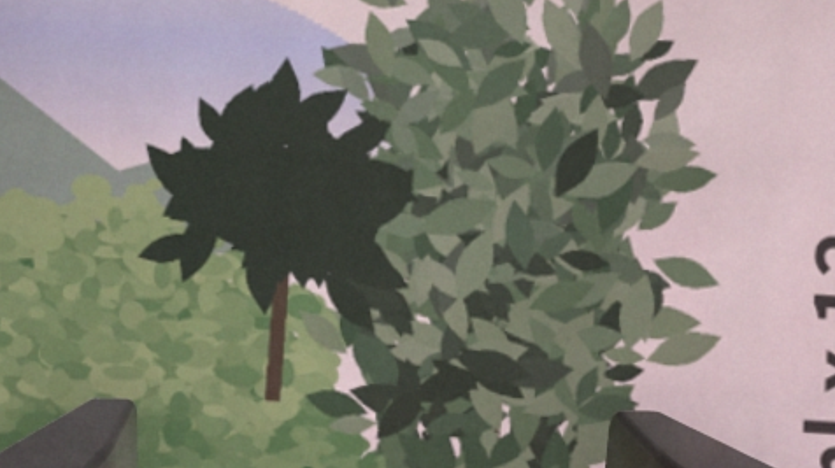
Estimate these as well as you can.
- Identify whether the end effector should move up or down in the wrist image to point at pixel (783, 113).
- up
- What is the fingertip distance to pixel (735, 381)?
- 6.7 centimetres
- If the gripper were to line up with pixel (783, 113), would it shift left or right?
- right
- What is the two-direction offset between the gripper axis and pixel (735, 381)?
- right: 5.1 centimetres; down: 1.2 centimetres
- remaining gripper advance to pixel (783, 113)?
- 5.1 centimetres
